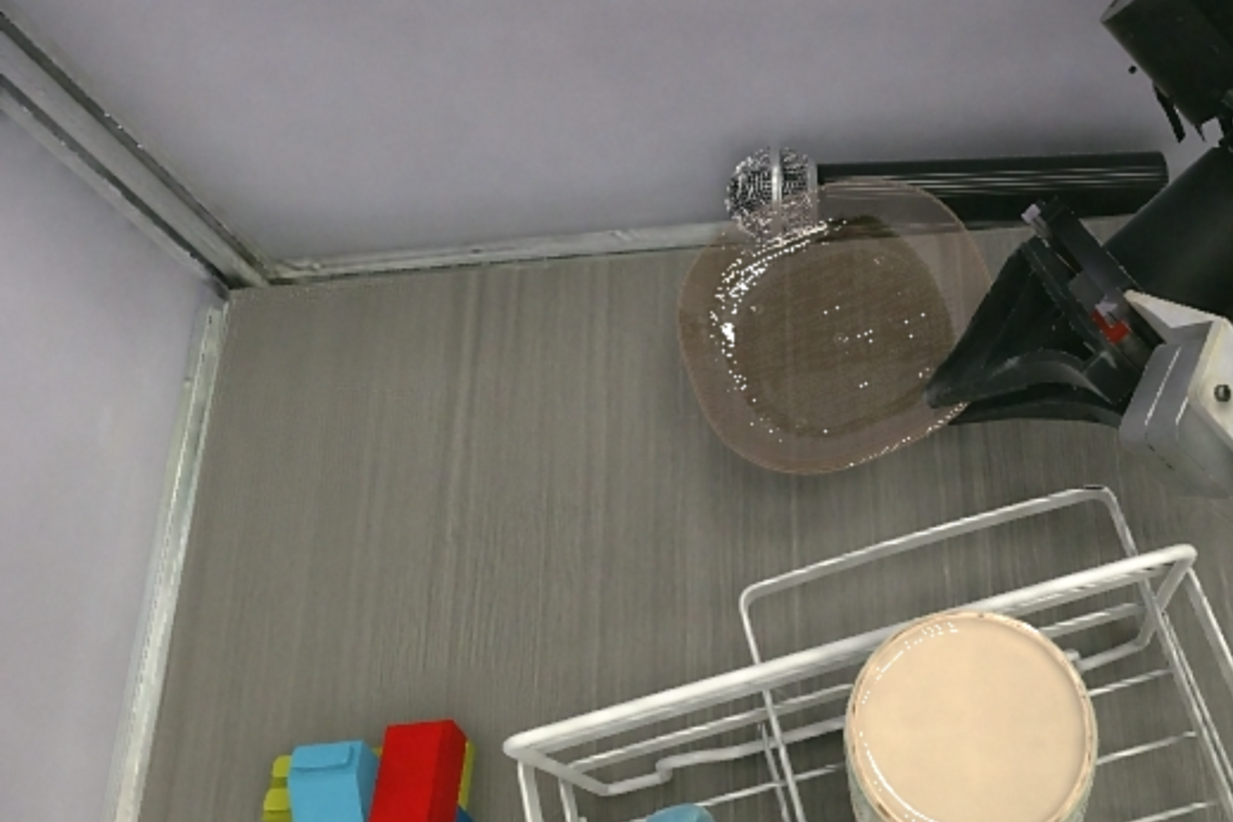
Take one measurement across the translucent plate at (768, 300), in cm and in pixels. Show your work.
Real size ≈ 14.5 cm
Edge pixels: (691, 384), (985, 266)
Size in the image = √((985 − 691)² + (384 − 266)²) = 317 px
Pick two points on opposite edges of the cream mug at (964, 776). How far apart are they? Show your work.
Real size ≈ 7.1 cm
Edge pixels: (848, 776), (1092, 778)
Size in the image = √((1092 − 848)² + (778 − 776)²) = 244 px
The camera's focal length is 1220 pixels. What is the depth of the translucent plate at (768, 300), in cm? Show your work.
Depth = focal length × real size ÷ size in the image = 1220 × 14.5 ÷ 317 = 55.8 cm
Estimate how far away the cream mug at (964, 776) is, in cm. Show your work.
Depth = focal length × real size ÷ size in the image = 1220 × 7.1 ÷ 244 = 35.5 cm
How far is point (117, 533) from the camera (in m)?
0.646
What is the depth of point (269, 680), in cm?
60.5
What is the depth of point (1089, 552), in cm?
56.4
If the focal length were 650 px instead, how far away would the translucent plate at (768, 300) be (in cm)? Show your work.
Depth = focal length × real size ÷ size in the image = 650 × 14.5 ÷ 317 = 29.7 cm
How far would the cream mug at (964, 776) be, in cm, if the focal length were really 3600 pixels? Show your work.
Depth = focal length × real size ÷ size in the image = 3600 × 7.1 ÷ 244 = 104.8 cm
